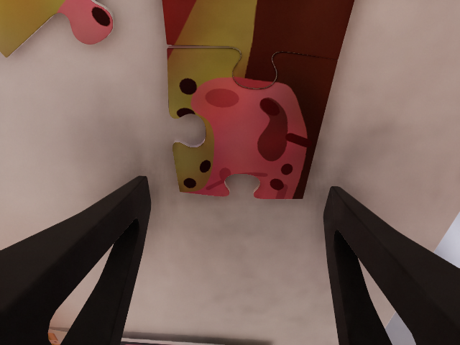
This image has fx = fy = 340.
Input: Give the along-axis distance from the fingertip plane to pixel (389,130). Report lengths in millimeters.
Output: Still 8 millimeters.
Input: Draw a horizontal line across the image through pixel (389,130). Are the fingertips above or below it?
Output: The fingertips appear below pixel (389,130) in the image.
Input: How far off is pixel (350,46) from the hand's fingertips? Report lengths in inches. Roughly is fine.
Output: 2 inches away.
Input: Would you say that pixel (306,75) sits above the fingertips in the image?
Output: Yes.
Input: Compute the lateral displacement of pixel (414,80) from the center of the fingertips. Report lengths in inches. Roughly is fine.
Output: My estimate is 2 inches right.
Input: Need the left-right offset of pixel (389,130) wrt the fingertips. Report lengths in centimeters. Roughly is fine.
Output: Roughly 5 centimeters right.
